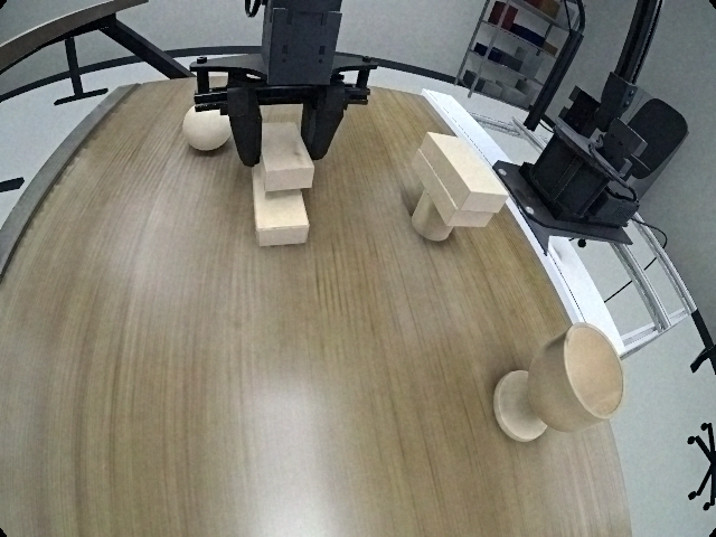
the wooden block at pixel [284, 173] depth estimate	0.160 m
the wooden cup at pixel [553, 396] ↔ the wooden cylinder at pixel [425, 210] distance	0.134 m
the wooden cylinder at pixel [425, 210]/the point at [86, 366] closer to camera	the point at [86, 366]
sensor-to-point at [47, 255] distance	0.127 m
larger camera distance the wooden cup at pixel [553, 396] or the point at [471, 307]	the point at [471, 307]
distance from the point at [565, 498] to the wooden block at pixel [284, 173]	0.246 m
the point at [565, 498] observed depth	0.108 m
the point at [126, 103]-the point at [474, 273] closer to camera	the point at [474, 273]
